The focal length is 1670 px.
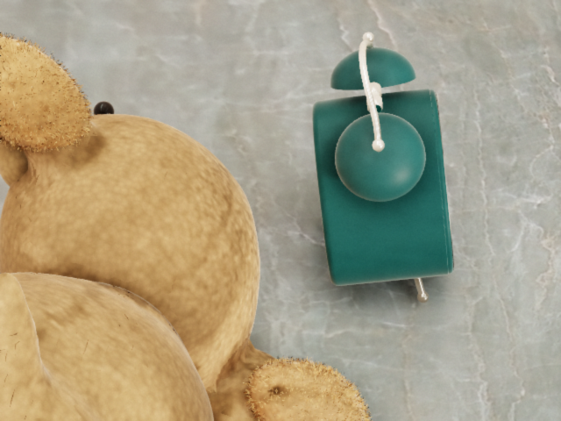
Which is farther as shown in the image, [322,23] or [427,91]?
[322,23]

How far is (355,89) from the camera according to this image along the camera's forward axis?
0.70m

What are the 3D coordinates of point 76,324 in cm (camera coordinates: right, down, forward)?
(-6.9, 3.8, 56.1)

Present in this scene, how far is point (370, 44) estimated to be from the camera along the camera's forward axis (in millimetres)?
700

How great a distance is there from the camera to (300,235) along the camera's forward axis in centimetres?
76.3

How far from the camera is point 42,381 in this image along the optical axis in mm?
518

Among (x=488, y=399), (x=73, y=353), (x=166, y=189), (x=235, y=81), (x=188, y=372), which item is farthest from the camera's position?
(x=235, y=81)

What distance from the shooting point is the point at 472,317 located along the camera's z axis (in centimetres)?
73.1

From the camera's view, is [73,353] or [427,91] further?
[427,91]

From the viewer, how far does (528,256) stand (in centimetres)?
75.8

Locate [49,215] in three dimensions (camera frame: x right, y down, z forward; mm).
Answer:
(-87, 2, 631)

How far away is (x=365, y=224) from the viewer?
2.283ft

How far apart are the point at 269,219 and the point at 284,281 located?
0.04 m

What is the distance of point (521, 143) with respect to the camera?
2.666ft

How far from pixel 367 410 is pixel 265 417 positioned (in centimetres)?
5.6

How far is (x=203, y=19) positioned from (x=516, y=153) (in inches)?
7.23

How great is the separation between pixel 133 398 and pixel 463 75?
351mm

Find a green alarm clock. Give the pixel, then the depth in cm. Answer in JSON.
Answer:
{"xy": [365, 174], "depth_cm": 67.2}
